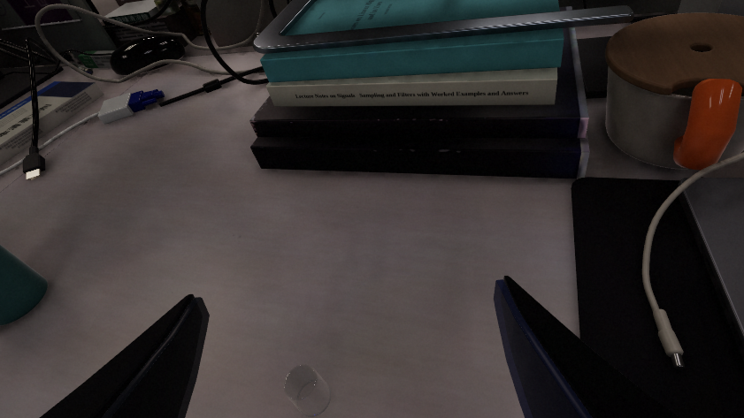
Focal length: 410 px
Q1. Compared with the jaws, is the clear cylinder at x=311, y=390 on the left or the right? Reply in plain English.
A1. For the clear cylinder at x=311, y=390, it's left.

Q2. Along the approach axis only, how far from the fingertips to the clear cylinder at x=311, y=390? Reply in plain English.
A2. 47 mm along the approach axis.

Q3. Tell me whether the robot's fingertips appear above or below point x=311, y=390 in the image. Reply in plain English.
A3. In the image, the robot's fingertips are above point x=311, y=390.

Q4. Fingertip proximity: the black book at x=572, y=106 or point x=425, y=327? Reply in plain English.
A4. Point x=425, y=327 is nearest.

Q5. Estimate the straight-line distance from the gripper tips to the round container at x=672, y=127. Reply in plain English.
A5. 281 mm from the fingertips.

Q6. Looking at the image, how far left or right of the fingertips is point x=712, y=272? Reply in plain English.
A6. 206 mm right or so.

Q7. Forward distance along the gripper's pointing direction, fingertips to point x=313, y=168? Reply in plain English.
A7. About 265 mm.

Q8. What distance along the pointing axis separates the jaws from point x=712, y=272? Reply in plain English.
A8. Around 90 mm to go.

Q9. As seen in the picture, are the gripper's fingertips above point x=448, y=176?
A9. No.

